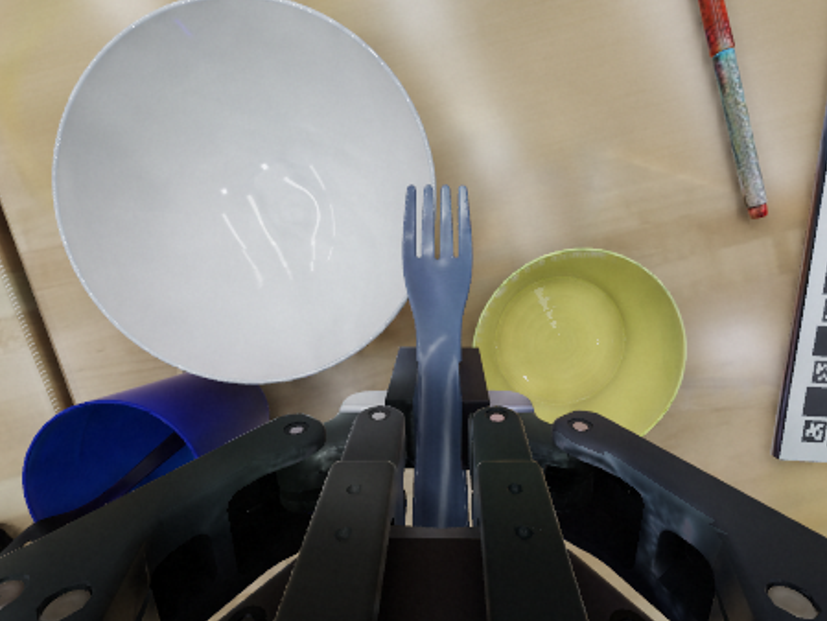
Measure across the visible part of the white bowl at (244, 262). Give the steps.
Physical size ≈ 17.9 cm
Opposite edges: (180, 368), (304, 5)
Apparent size = √((304 - 180)² + (368 - 5)²) = 384 px
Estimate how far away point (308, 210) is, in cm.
26.6
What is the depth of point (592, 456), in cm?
8.9
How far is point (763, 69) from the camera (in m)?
0.27
